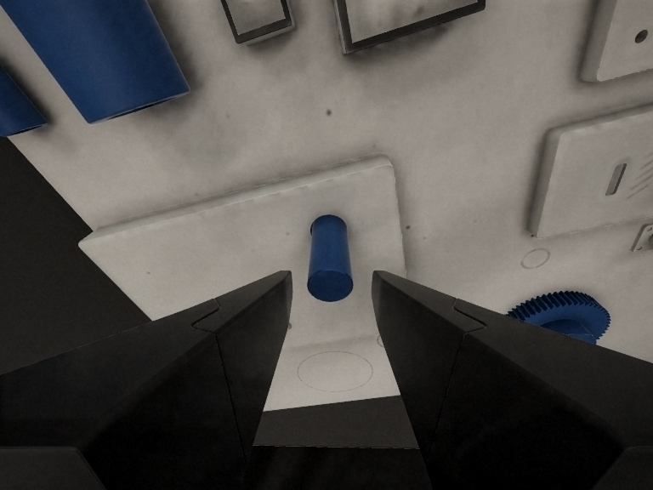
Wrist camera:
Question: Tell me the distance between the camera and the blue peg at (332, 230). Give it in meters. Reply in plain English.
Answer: That's 0.107 metres.

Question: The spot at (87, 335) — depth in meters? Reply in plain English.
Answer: Somewhere near 0.199 metres.

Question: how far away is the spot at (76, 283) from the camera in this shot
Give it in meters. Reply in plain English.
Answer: The depth is 0.168 metres.

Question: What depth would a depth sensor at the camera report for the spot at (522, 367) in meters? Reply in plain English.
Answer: Close to 0.031 metres.

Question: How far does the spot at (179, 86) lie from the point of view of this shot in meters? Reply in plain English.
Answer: Somewhere near 0.084 metres.

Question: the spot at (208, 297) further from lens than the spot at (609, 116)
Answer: yes

